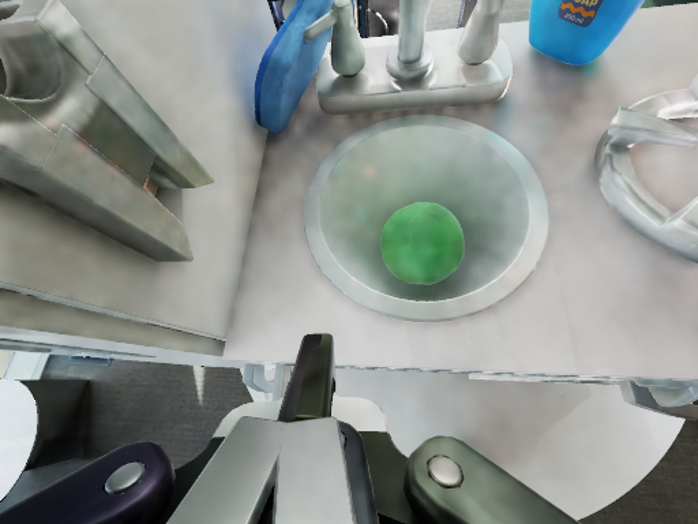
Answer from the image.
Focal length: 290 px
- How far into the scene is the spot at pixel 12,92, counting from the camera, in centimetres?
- approximately 8 cm
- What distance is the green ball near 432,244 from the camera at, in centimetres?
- approximately 20 cm
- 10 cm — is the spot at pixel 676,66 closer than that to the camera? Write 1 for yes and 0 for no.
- 0
